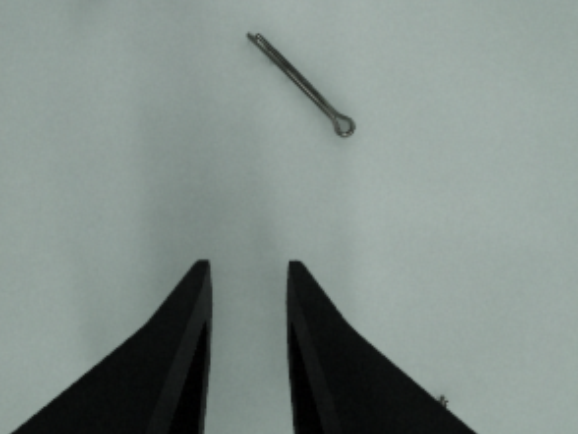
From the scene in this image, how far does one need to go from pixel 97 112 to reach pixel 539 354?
22.6cm

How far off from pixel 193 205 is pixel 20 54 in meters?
0.092

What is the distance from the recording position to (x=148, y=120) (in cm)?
15.1

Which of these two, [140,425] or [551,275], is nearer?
[140,425]

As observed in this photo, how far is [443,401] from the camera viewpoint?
18.2 centimetres

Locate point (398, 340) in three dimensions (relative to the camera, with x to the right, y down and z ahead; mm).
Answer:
(46, 52, 178)

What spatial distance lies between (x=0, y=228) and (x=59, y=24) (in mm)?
85

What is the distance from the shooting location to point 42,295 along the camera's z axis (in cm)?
15.9

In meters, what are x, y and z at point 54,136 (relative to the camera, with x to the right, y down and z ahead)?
(-0.088, -0.030, 0.148)

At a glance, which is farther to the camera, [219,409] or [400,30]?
[219,409]

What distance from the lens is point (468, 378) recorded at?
0.611 ft

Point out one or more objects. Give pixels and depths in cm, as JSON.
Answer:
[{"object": "silver cotter pin", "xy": [299, 83], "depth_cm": 15.1}]

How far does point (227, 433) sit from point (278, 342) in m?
0.051

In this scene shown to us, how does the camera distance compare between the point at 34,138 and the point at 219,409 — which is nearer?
the point at 34,138

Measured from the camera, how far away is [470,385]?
187mm

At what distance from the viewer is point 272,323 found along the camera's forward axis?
0.170 meters

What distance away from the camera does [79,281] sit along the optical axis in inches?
6.27

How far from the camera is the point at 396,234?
16.9 cm
